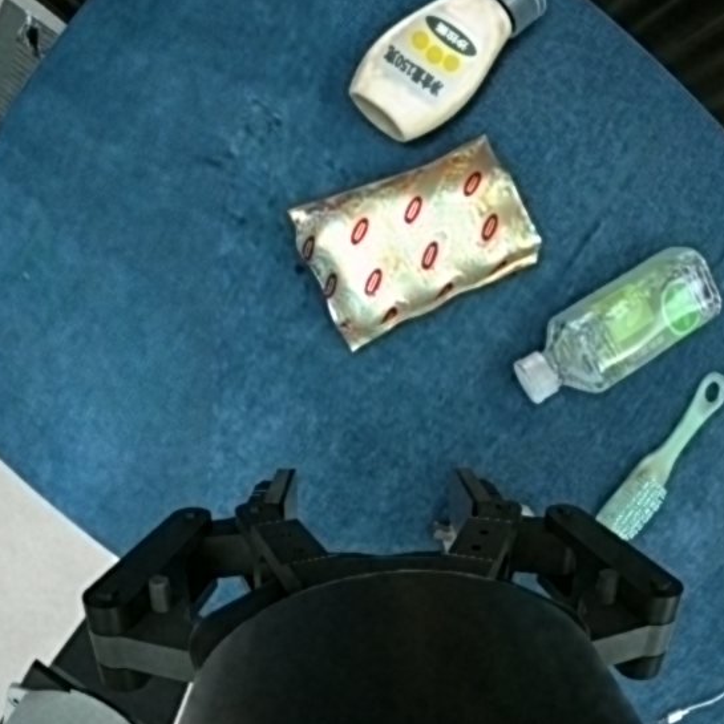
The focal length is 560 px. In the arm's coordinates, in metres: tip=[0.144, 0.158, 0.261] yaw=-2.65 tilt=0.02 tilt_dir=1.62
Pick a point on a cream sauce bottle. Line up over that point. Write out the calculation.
Cream sauce bottle: pixel (466, 41)
Where the gripper would land: (365, 389)
Offset right in the image: about 0.063 m
Offset up in the image: about 0.233 m
Image right, in the arm's axes = (cos(yaw), sin(yaw)) = (cos(-2.65), sin(-2.65)) = (-0.882, -0.472)
Image up, in the arm's axes = (-sin(yaw), cos(yaw)) = (0.472, -0.882)
Move = offset right * image right + offset up * image up = 0.063 * (-0.882, -0.472) + 0.233 * (0.472, -0.882) = (0.054, -0.235) m
Goal = tip + move = (0.144, 0.158) + (0.054, -0.235) = (0.198, -0.077) m
Length of the move = sqrt(0.054^2 + (-0.235)^2) = 0.241 m
Already lined up (within 0.02 m)? 0.241 >= 0.02, so no
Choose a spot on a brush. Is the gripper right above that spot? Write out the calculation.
Brush: pixel (647, 486)
Where the gripper would land: (365, 389)
Offset right in the image: about 0.220 m
Offset up in the image: about -0.076 m
Image right, in the arm's axes = (cos(yaw), sin(yaw)) = (cos(-2.65), sin(-2.65)) = (-0.882, -0.472)
Image up, in the arm's axes = (-sin(yaw), cos(yaw)) = (0.472, -0.882)
Move = offset right * image right + offset up * image up = 0.220 * (-0.882, -0.472) + (-0.076) * (0.472, -0.882) = (-0.230, -0.037) m
Goal = tip + move = (0.144, 0.158) + (-0.230, -0.037) = (-0.086, 0.121) m
Length of the move = sqrt((-0.230)^2 + (-0.037)^2) = 0.233 m
Lined up (within 0.02 m)? 0.233 >= 0.02, so no
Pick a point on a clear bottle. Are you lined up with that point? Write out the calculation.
Clear bottle: pixel (686, 299)
Where the gripper would land: (365, 389)
Offset right in the image: about 0.214 m
Offset up in the image: about 0.070 m
Image right, in the arm's axes = (cos(yaw), sin(yaw)) = (cos(-2.65), sin(-2.65)) = (-0.882, -0.472)
Image up, in the arm's axes = (-sin(yaw), cos(yaw)) = (0.472, -0.882)
Move = offset right * image right + offset up * image up = 0.214 * (-0.882, -0.472) + 0.070 * (0.472, -0.882) = (-0.156, -0.163) m
Goal = tip + move = (0.144, 0.158) + (-0.156, -0.163) = (-0.012, -0.005) m
Length of the move = sqrt((-0.156)^2 + (-0.163)^2) = 0.226 m
Lined up (within 0.02 m)? 0.226 >= 0.02, so no
